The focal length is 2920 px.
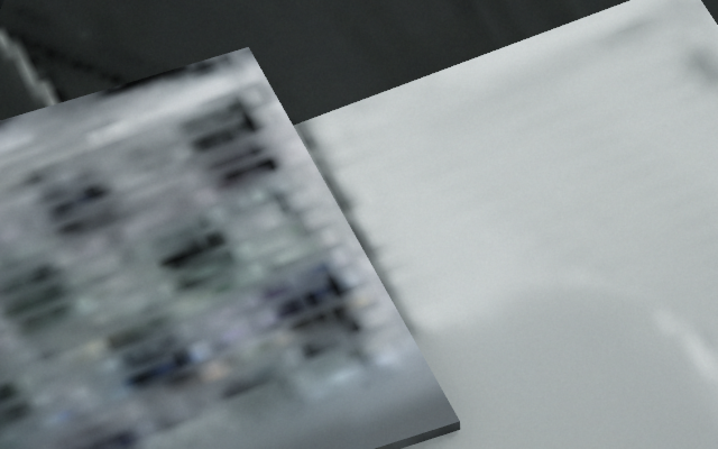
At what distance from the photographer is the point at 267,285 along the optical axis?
73.2 cm

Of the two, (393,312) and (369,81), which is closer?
(393,312)

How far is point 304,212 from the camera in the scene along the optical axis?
2.443ft

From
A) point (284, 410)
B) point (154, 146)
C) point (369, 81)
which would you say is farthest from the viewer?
point (369, 81)

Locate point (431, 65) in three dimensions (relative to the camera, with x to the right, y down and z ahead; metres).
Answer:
(0.039, -0.085, 1.559)

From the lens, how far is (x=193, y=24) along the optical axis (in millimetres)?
1585

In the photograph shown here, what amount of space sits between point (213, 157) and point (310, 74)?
2.645 feet

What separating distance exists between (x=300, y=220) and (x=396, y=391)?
0.188 feet

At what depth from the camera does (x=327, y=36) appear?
1575 mm

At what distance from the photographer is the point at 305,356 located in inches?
28.31

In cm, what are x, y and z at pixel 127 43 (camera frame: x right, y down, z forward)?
(-12.5, -9.8, 158.0)

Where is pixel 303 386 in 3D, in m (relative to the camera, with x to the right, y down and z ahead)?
(-0.014, 0.040, 0.714)

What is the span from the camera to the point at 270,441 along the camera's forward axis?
70.5 centimetres

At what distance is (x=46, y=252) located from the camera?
742 mm

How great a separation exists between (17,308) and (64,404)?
0.03m

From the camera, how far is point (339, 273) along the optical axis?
0.73m

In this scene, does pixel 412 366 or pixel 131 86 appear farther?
pixel 131 86

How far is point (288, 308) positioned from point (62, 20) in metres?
0.89

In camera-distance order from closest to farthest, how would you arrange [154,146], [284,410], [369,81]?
[284,410]
[154,146]
[369,81]

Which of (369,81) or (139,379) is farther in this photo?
(369,81)

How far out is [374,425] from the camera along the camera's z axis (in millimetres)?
706

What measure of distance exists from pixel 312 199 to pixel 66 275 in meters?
0.07

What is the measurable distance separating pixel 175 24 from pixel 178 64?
2.8cm
